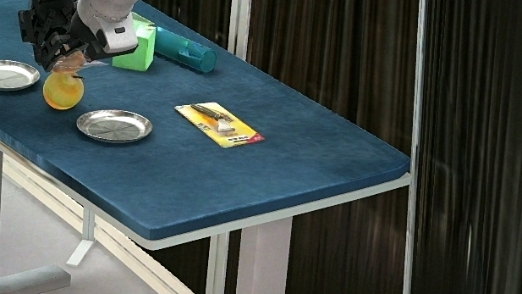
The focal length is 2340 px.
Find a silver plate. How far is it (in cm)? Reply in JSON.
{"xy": [109, 130], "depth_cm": 423.5}
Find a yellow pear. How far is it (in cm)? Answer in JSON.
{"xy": [57, 87], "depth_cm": 427.3}
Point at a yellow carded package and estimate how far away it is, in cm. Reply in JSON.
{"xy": [218, 119], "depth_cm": 424.8}
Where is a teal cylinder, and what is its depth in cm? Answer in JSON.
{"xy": [171, 50], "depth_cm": 455.8}
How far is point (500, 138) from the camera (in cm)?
410.1
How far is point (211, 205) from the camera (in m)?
3.977
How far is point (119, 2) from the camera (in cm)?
405.6
